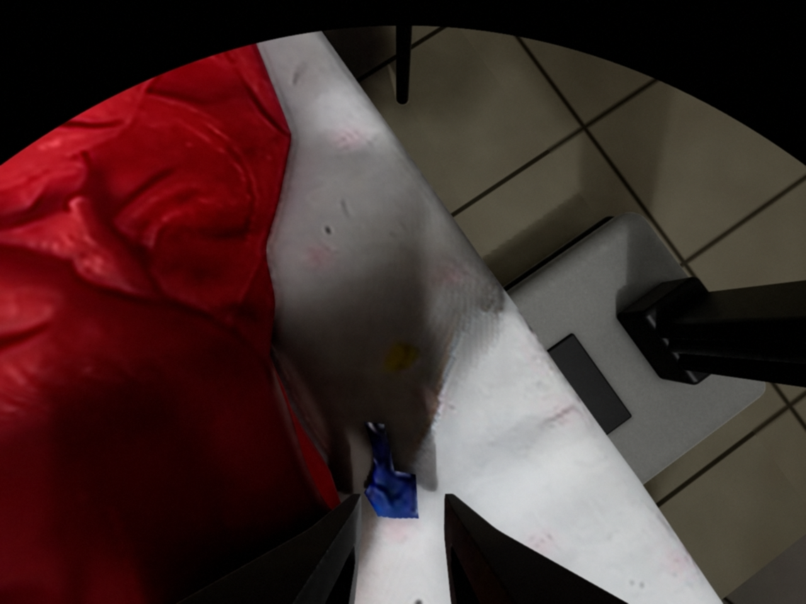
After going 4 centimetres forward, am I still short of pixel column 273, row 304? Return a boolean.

false

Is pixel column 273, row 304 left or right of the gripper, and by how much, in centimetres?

Around 4.6 centimetres to the left.

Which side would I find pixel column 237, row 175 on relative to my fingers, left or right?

Left.

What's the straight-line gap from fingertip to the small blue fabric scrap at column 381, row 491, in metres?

Estimated at 0.011 metres.

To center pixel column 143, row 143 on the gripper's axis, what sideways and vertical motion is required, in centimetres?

The gripper should go 8.7 centimetres to the left and 11.9 centimetres up.

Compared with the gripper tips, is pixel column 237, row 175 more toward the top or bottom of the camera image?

Pixel column 237, row 175 is nearer the top of the camera image than the gripper tips.

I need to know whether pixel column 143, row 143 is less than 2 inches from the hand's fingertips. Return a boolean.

false

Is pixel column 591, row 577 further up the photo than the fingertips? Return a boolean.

False.

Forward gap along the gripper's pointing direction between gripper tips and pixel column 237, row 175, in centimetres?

1.5 centimetres from the fingertips.

